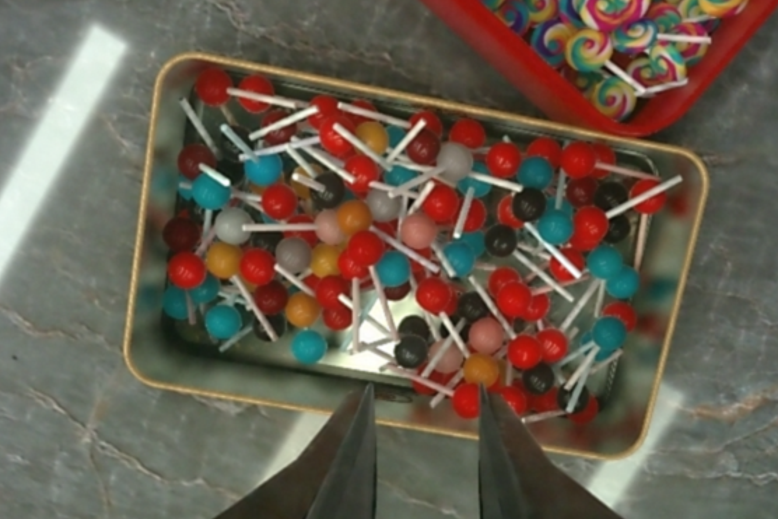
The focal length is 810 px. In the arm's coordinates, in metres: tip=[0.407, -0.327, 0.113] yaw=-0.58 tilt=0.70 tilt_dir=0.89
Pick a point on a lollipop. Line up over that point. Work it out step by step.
Lollipop: at (372, 246)
Going straight down, the gripper lands at: (399, 271)
Gap right in the image ≈ -0.010 m
Gap up in the image ≈ 0.010 m
Image right, in the arm's axes = (cos(yaw), sin(yaw)) = (cos(-0.58), sin(-0.58)) = (0.836, -0.548)
Image up, in the arm's axes = (-sin(yaw), cos(yaw)) = (0.548, 0.836)
Move = gap right × image right + gap up × image up = -0.010 × (0.836, -0.548) + 0.010 × (0.548, 0.836) = (-0.003, 0.014) m
Goal = tip + move = (0.407, -0.327) + (-0.003, 0.014) = (0.404, -0.313) m
Length of the move = √((-0.003)² + 0.014²) = 0.014 m
Lined up before moving (within 0.02 m)? 0.014 < 0.02, so yes
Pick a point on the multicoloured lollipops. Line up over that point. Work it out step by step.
Multicoloured lollipops: at (419, 221)
Going straight down, the gripper lands at: (399, 271)
Gap right in the image ≈ 0.007 m
Gap up in the image ≈ 0.018 m
Image right, in the arm's axes = (cos(yaw), sin(yaw)) = (cos(-0.58), sin(-0.58)) = (0.836, -0.548)
Image up, in the arm's axes = (-sin(yaw), cos(yaw)) = (0.548, 0.836)
Move = gap right × image right + gap up × image up = 0.007 × (0.836, -0.548) + 0.018 × (0.548, 0.836) = (0.016, 0.011) m
Goal = tip + move = (0.407, -0.327) + (0.016, 0.011) = (0.423, -0.316) m
Length of the move = √(0.016² + 0.011²) = 0.019 m
Lined up before moving (within 0.02 m)? 0.019 < 0.02, so yes
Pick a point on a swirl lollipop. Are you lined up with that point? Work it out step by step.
Swirl lollipop: at (621, 41)
Going straight down, the gripper lands at: (399, 271)
Gap right in the image ≈ 0.083 m
Gap up in the image ≈ 0.083 m
Image right, in the arm's axes = (cos(yaw), sin(yaw)) = (cos(-0.58), sin(-0.58)) = (0.836, -0.548)
Image up, in the arm's axes = (-sin(yaw), cos(yaw)) = (0.548, 0.836)
Move = gap right × image right + gap up × image up = 0.083 × (0.836, -0.548) + 0.083 × (0.548, 0.836) = (0.115, 0.024) m
Goal = tip + move = (0.407, -0.327) + (0.115, 0.024) = (0.522, -0.303) m
Length of the move = √(0.115² + 0.024²) = 0.117 m
Lined up (within 0.02 m)? 0.117 ≥ 0.02, so no
